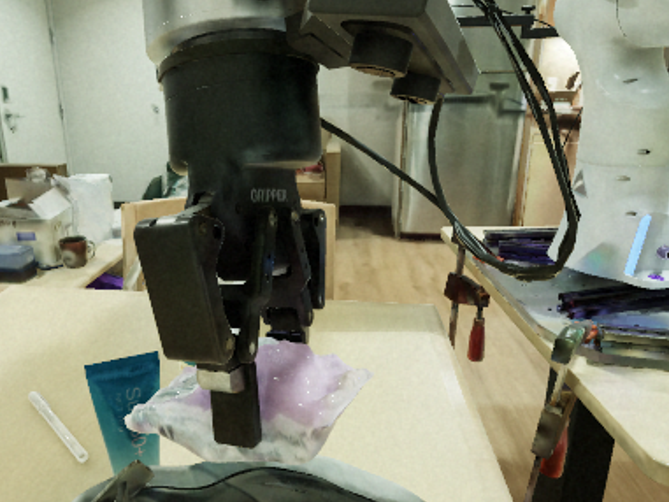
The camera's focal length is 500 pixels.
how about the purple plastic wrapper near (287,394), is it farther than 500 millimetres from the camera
Nope.

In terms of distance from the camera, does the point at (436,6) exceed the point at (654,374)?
Nope.

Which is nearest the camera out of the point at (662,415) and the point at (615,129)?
The point at (662,415).

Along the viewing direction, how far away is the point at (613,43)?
665 millimetres.

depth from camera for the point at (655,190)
671 millimetres.

